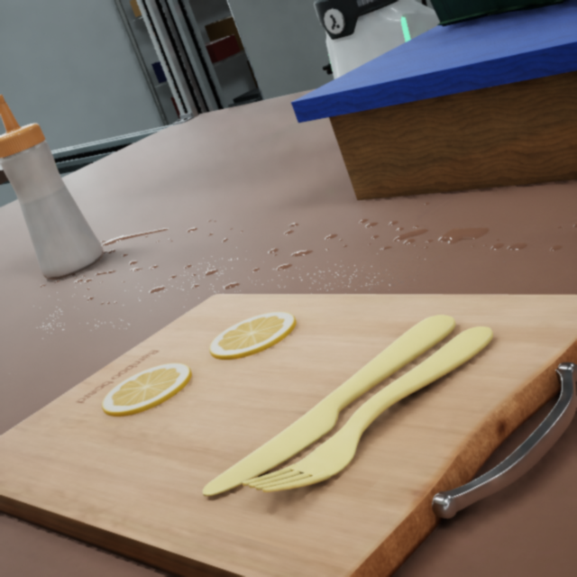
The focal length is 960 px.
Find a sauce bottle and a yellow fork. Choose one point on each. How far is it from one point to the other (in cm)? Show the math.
Sauce bottle: at (38, 190), depth ≈ 100.0 cm
Yellow fork: at (306, 470), depth ≈ 42.5 cm
Gap in the image plane ≈ 32.5 cm
Depth gap = 100.0 - 42.5 = 57.5 cm
Straight-line distance = √(gap in the image plane² + depth gap²) = √(32.5² + 57.5²) = 66.0 cm
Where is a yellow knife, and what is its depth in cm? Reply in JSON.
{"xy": [313, 431], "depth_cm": 45.9}
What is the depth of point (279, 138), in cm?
136.1
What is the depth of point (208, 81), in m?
1.92
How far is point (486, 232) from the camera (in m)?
0.69
